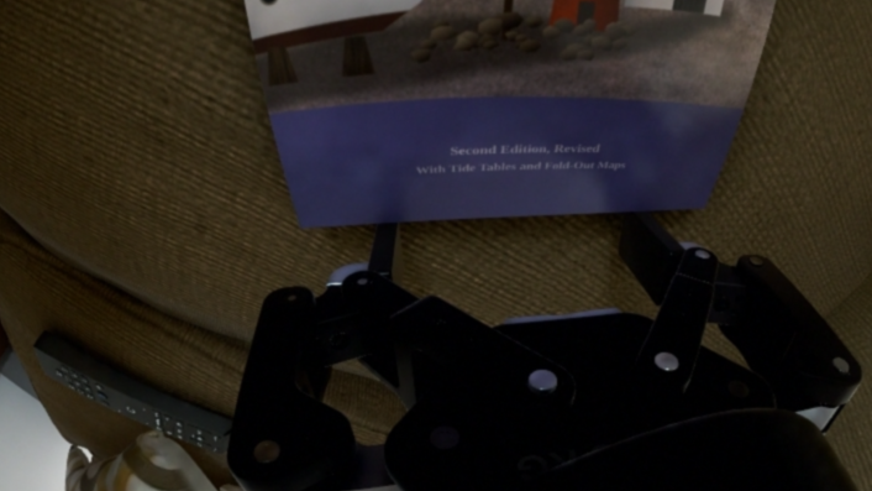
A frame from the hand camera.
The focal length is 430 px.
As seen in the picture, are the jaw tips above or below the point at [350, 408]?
above
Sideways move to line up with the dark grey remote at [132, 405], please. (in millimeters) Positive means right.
-254
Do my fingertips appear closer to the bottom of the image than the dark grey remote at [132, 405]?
no
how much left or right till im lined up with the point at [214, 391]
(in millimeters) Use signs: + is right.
-184
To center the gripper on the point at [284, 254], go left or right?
left
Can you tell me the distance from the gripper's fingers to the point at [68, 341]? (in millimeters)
336
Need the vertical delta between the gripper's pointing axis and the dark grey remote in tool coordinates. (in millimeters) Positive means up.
-145
